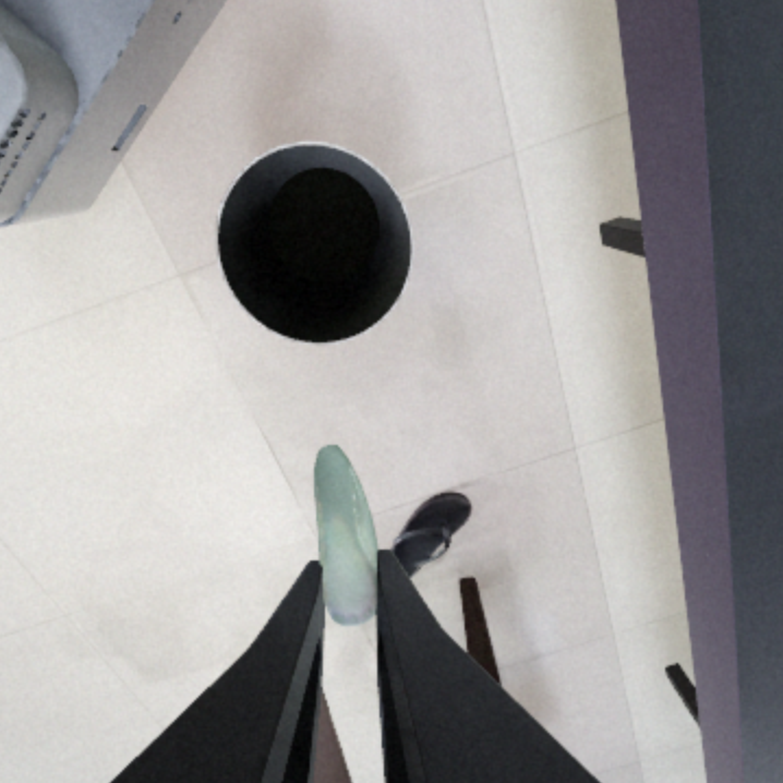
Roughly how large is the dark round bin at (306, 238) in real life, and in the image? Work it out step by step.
Physical span ≈ 24.6 cm
Edges: (314, 142), (314, 344)
Span in pixels = 344 − 142 = 202 px
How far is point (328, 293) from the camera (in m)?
0.854
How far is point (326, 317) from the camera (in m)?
0.751
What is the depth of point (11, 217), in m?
0.606
